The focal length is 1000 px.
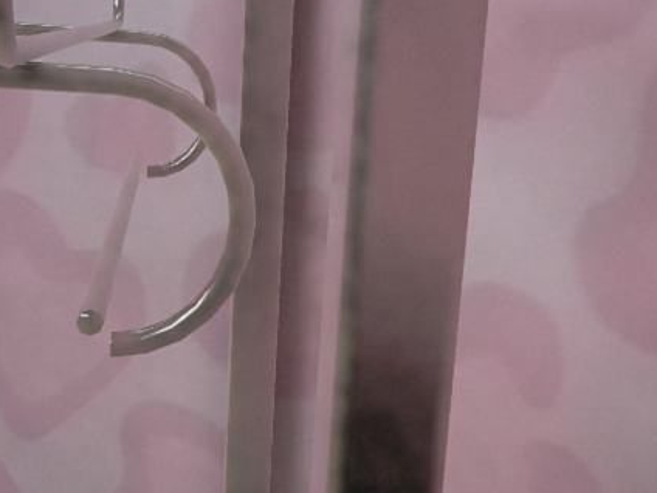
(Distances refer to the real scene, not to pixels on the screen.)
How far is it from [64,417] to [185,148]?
0.313 feet

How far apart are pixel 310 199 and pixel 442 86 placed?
0.574 ft

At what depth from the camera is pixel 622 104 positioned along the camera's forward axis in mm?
224

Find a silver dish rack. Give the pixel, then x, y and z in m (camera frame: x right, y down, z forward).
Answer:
(357, 458), at (0.003, 0.020, 0.095)

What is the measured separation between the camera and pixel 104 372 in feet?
0.991

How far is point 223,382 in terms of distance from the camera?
28.5 cm

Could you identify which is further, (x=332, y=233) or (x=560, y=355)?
(x=560, y=355)

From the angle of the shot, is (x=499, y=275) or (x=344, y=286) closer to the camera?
(x=344, y=286)

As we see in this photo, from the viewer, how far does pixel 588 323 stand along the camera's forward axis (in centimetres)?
23.7

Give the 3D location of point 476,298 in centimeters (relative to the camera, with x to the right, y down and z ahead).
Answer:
(3.7, 1.3, 24.8)

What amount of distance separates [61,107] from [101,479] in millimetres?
112

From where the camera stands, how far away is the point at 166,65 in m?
0.274

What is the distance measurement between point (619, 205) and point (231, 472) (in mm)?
120

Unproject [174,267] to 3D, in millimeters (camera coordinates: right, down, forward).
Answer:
(-43, 6, 285)

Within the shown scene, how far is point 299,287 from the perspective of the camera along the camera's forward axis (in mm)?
269

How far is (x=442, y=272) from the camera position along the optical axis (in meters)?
0.092

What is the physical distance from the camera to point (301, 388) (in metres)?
0.274

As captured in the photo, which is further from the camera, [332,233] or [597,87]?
[597,87]
